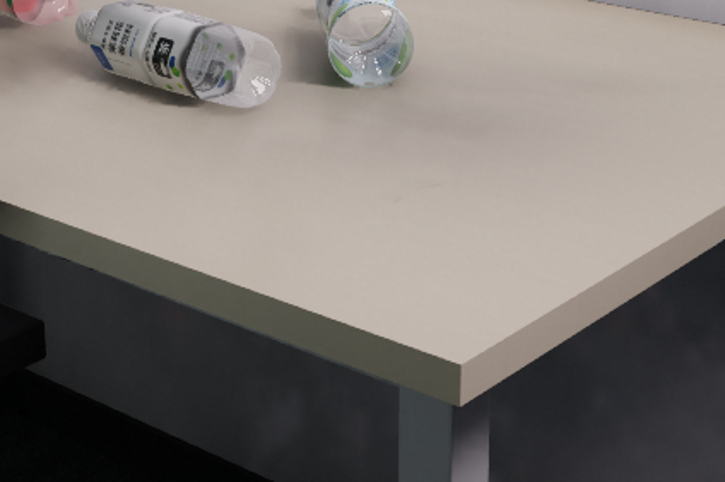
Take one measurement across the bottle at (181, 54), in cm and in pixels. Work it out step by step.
True size ≈ 6.3 cm
Endpoints: (171, 90), (193, 13)
Apparent size = √((193 − 171)² + (90 − 13)²) = 80 px
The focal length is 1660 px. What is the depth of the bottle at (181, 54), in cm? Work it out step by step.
Depth = focal length × true size ÷ apparent size = 1660 × 6.3 ÷ 80 = 130.7 cm
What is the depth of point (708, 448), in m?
1.622
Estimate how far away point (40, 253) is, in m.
2.275
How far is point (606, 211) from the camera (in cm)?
107.8
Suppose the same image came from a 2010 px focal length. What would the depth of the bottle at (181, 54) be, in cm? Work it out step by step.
Depth = focal length × true size ÷ apparent size = 2010 × 6.3 ÷ 80 = 158.3 cm
